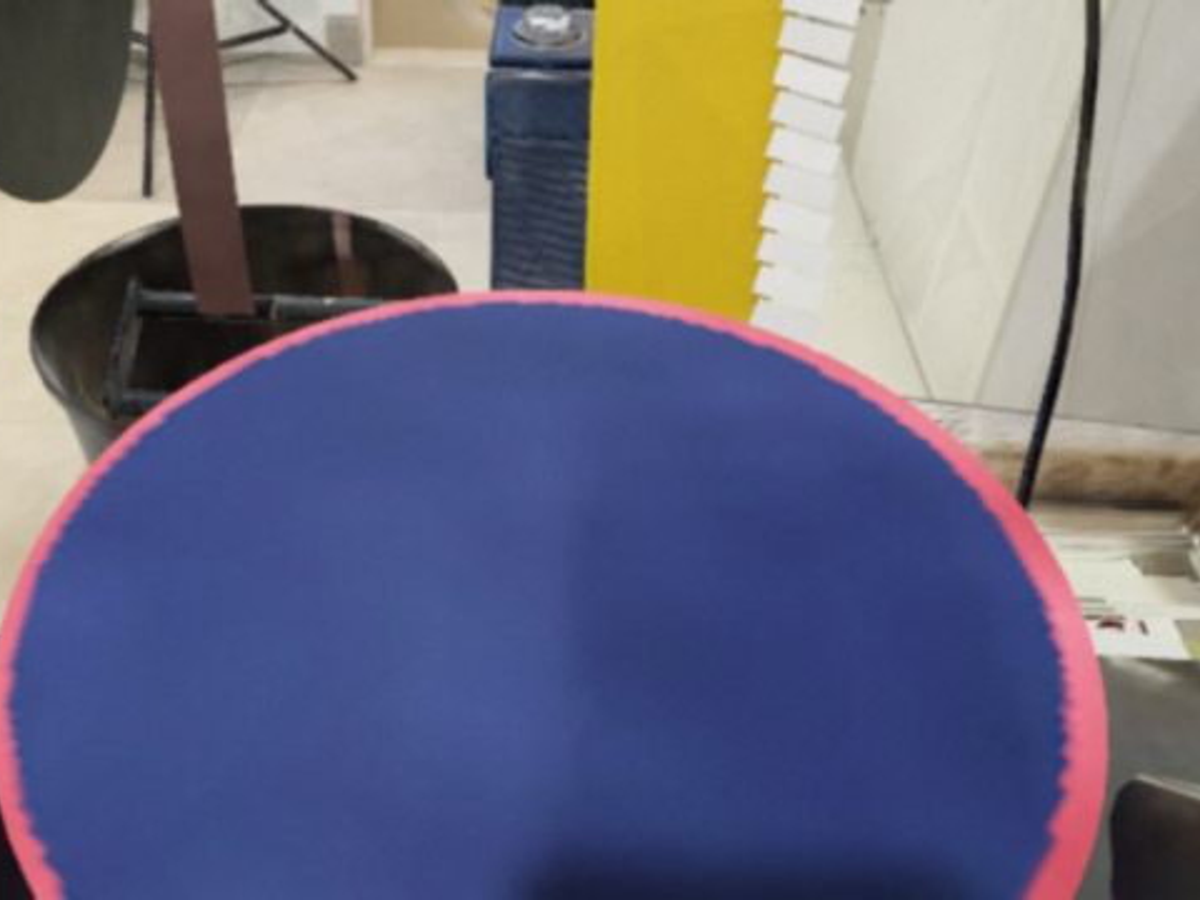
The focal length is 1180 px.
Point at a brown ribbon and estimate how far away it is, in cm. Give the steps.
Position in the image: (221, 228)
Endpoints: (170, 161), (232, 153)
Apparent span = √((232 - 170)² + (161 - 153)²) = 63 px
Actual span ≈ 3.8 cm
Distance from the camera = focal length × actual span / apparent span = 1180 × 3.8 / 63 = 71.2 cm
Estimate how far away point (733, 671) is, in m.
0.102
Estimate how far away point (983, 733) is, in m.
0.097
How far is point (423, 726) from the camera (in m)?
0.097
